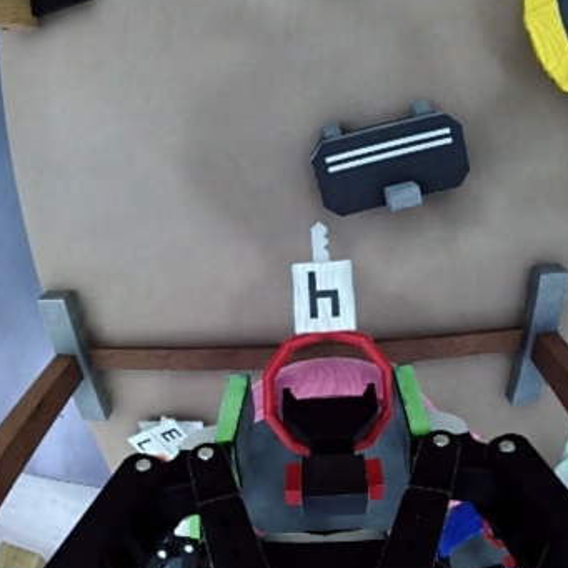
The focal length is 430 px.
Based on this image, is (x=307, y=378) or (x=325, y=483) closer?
(x=325, y=483)

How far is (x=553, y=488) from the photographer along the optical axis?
86 mm

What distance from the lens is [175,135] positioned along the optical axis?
0.311 m

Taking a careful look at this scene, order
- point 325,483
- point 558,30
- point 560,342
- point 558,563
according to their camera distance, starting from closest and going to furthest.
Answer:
point 558,563, point 325,483, point 558,30, point 560,342

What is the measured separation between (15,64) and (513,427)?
0.632 meters

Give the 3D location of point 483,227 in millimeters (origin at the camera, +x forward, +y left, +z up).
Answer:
(330, -168, 46)

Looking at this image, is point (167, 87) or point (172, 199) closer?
point (167, 87)

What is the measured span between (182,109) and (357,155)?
0.138m

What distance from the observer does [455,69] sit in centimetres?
27.7

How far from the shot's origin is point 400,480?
291 mm

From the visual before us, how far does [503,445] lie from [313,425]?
0.108 meters

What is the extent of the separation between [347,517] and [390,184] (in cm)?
25.2

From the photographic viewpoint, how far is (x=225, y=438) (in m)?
0.126

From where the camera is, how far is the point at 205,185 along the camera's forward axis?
12.87 inches

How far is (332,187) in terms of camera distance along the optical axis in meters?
0.289

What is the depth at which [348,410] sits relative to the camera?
0.674ft

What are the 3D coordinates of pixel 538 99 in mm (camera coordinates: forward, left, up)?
(280, -208, 147)
